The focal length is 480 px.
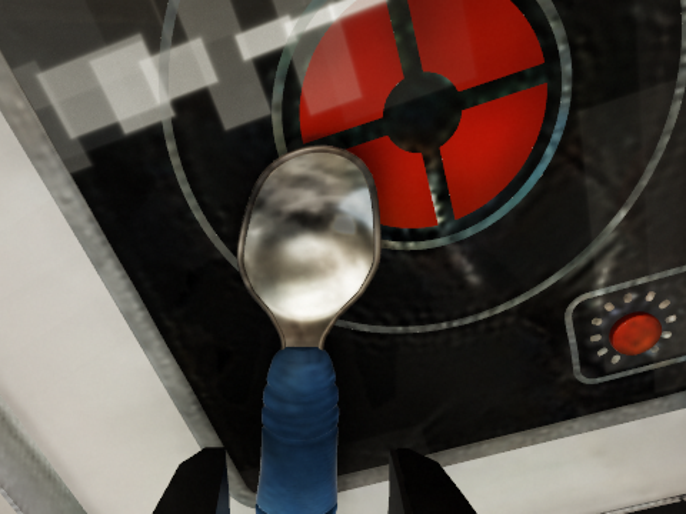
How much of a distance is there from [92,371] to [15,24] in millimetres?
86

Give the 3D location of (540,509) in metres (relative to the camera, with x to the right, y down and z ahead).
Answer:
(0.064, 0.082, 0.162)

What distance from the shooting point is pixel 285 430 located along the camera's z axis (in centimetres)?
11.8

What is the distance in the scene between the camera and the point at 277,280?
11.2 cm

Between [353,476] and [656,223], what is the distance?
10.4 cm

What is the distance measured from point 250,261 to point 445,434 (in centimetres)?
7.7

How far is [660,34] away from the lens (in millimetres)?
99

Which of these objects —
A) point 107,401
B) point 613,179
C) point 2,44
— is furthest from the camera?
point 107,401

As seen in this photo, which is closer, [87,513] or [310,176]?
[310,176]

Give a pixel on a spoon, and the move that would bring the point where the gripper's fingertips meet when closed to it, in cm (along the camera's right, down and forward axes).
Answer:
(287, 246), offset (-0.5, -5.5, -0.9)

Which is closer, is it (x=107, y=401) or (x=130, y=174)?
(x=130, y=174)

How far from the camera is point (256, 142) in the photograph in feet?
0.331

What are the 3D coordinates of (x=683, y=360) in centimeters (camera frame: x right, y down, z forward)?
(8.9, 2.7, 13.4)

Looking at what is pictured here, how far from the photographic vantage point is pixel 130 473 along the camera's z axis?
0.144m

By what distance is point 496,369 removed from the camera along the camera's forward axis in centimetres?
13.1

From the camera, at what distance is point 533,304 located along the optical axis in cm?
12.3

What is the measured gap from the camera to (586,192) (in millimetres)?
112
